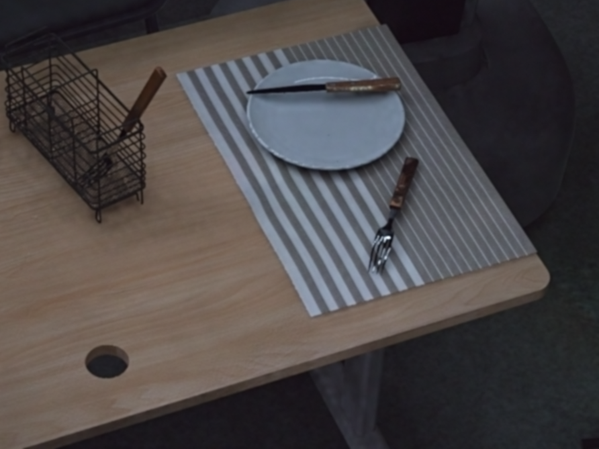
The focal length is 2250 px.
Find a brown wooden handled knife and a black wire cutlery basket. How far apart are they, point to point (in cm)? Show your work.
Brown wooden handled knife: at (377, 84), depth ≈ 292.3 cm
Black wire cutlery basket: at (50, 113), depth ≈ 271.2 cm
Difference in the image plane ≈ 39.9 cm
Depth difference = 292.3 − 271.2 = 21.1 cm
Total distance = √(difference in the image plane² + depth difference²) = √(39.9² + 21.1²) = 45.1 cm
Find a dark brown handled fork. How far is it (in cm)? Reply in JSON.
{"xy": [407, 165], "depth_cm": 284.5}
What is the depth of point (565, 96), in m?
3.50
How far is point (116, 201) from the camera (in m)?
2.75
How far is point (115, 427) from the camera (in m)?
2.56
